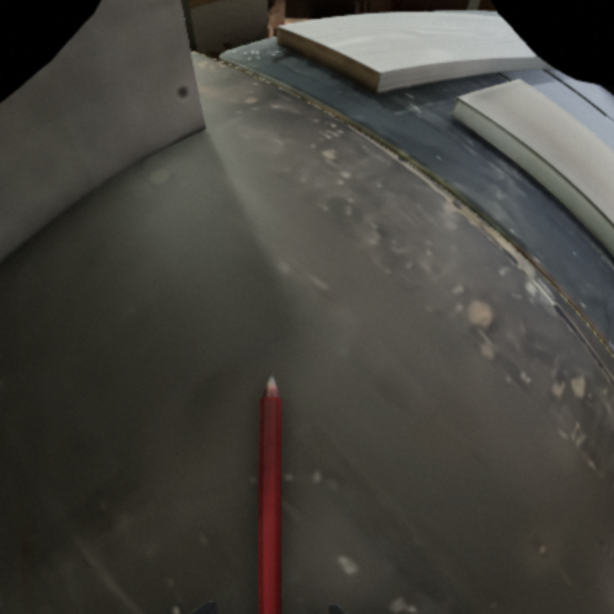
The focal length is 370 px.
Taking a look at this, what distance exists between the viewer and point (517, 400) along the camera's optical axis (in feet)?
0.456

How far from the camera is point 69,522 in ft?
0.347

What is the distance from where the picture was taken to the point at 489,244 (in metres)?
0.180

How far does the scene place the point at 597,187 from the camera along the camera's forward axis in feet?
0.639

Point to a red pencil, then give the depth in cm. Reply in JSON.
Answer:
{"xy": [264, 498], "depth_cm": 11.3}

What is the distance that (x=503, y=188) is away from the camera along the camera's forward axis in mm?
208

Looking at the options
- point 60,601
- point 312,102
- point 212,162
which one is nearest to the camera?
point 60,601

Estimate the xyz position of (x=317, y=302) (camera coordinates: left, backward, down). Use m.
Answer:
(-0.004, -0.155, -0.002)

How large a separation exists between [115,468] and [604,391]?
234 millimetres

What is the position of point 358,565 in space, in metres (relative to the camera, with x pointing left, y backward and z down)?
(-0.019, -0.106, 0.091)

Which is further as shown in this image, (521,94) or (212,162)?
(521,94)

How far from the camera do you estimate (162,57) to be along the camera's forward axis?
0.158m

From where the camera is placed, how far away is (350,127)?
0.727 feet

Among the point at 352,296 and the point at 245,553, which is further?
the point at 352,296

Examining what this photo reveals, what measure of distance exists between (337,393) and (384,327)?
3.5 cm

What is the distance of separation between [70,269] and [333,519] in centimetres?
17.1

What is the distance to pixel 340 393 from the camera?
13.7 cm

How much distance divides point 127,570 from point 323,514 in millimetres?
80
